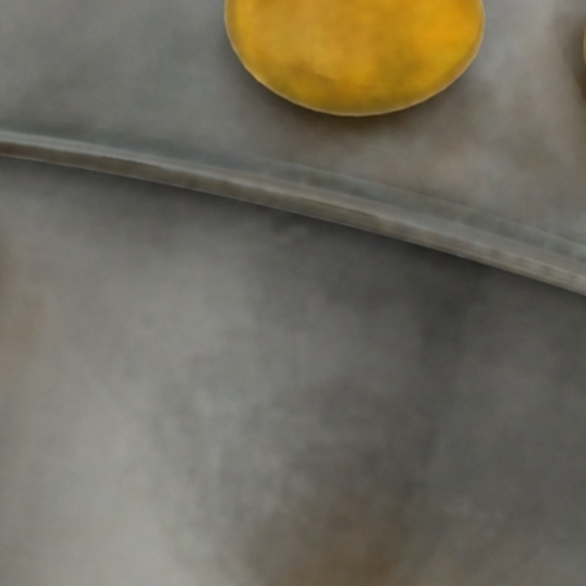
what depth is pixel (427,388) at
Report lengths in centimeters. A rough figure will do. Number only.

15

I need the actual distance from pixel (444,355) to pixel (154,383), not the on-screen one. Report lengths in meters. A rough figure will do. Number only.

0.09

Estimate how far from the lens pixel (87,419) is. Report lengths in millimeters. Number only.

157

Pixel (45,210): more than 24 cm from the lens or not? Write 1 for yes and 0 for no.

0

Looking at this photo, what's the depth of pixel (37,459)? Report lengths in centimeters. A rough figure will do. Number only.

16

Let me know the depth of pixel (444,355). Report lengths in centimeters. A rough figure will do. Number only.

15

